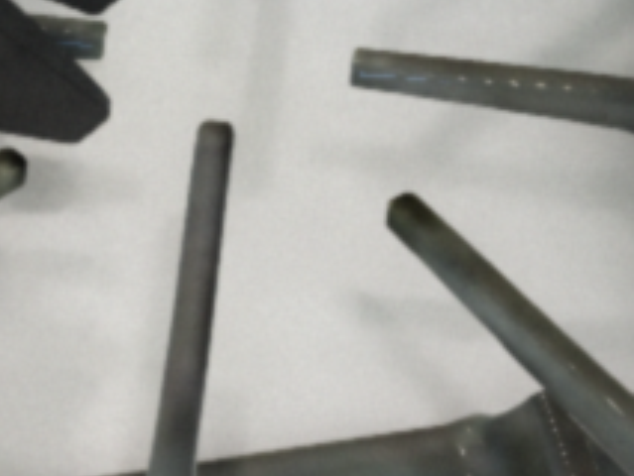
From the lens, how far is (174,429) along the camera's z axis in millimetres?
334

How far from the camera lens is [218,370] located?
16.20 inches

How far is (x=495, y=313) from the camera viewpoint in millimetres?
362

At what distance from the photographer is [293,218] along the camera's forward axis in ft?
1.44

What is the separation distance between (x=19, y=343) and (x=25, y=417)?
17 millimetres

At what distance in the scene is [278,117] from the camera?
45.6 cm

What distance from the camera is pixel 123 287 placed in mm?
422

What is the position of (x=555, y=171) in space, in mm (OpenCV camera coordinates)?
(48, -13, 453)

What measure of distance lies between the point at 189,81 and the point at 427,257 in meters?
0.10

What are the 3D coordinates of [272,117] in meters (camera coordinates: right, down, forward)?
(-0.009, -0.024, 0.455)

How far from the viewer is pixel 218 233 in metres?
0.37

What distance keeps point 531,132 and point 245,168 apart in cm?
6.0

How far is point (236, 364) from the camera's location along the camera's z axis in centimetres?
41.3

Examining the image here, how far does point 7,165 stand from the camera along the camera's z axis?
374 millimetres

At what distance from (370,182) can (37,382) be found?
82 millimetres

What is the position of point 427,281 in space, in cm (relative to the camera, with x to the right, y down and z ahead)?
(2.1, 0.8, 43.1)
